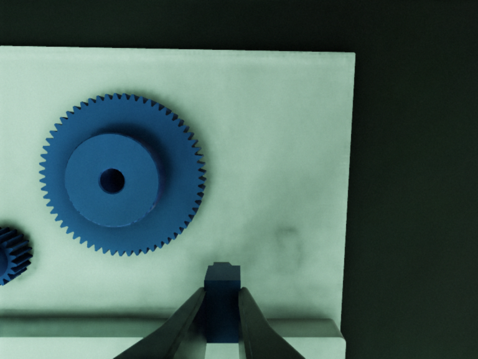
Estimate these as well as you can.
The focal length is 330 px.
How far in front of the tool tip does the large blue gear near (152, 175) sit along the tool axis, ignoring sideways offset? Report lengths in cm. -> Still 2.5 centimeters.
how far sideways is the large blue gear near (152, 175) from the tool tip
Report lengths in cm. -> From here, 2.4 centimeters to the left.
